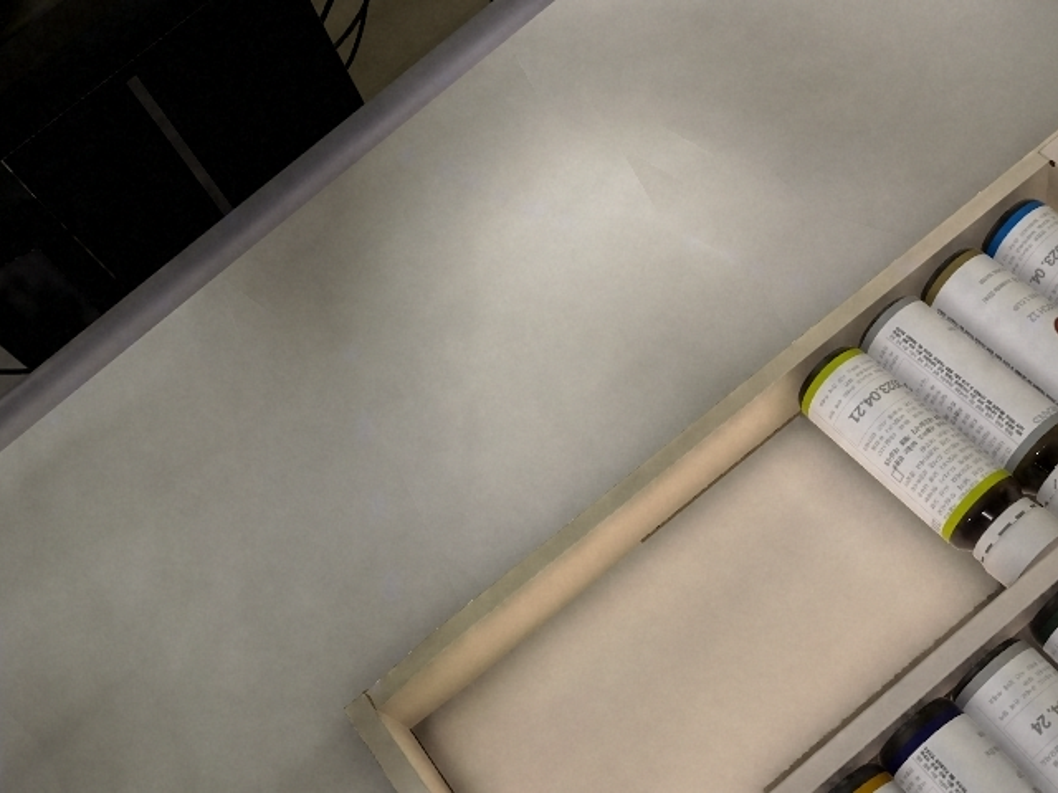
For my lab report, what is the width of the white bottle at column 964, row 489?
~2.4cm

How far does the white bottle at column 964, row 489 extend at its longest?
~6.3cm

